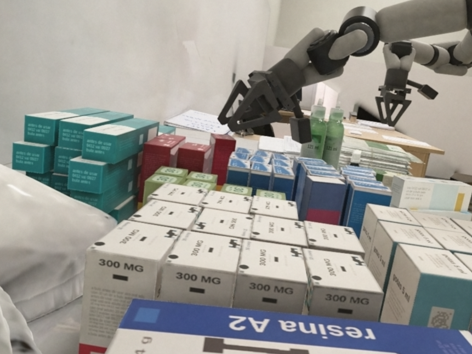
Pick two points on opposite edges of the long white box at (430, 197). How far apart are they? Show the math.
Actual size ~ 5.6 cm
Edge pixels: (429, 209), (432, 178)
Apparent size = sqrt((432 - 429)**2 + (209 - 178)**2) = 31 px
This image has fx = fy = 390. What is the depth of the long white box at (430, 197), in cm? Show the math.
Distance from the camera = focal length * actual size / apparent size = 390 * 5.6 / 31 = 70.5 cm
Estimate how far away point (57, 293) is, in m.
0.30
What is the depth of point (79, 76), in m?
0.86
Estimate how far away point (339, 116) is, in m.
0.80
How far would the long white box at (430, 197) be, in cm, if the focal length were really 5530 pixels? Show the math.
Distance from the camera = focal length * actual size / apparent size = 5530 * 5.6 / 31 = 999.0 cm
